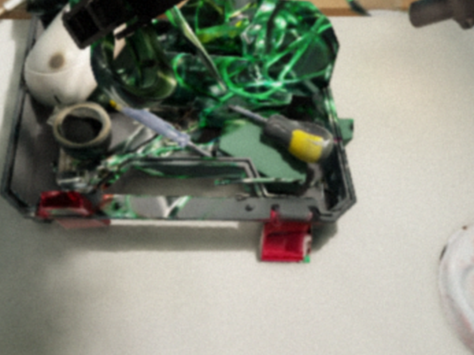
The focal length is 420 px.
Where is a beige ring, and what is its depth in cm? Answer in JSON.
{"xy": [103, 137], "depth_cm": 36.9}
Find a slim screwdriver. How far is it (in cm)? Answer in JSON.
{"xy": [165, 132], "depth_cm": 39.0}
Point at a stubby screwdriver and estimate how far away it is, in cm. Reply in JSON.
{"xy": [311, 141], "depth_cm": 34.8}
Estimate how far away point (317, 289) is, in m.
0.36
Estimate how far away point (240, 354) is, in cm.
34.1
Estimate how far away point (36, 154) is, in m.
0.39
